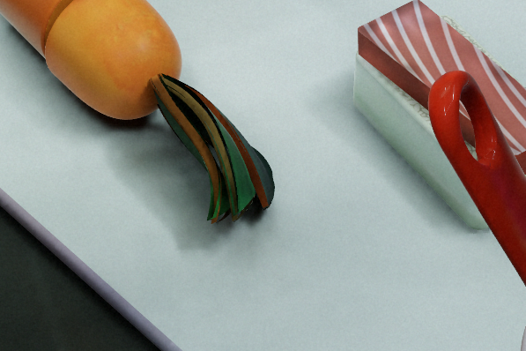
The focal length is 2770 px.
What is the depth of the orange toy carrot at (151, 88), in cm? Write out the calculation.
Physical size ≈ 9.5 cm
Edges: (68, 5), (269, 206)
Size in pixels = √((269 - 68)² + (206 - 5)²) = 284 px
Depth = focal length × physical size / size in pixels = 2770 × 9.5 / 284 = 92.7 cm
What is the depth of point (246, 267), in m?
0.86
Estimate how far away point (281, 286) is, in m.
0.85
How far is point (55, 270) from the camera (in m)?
0.87
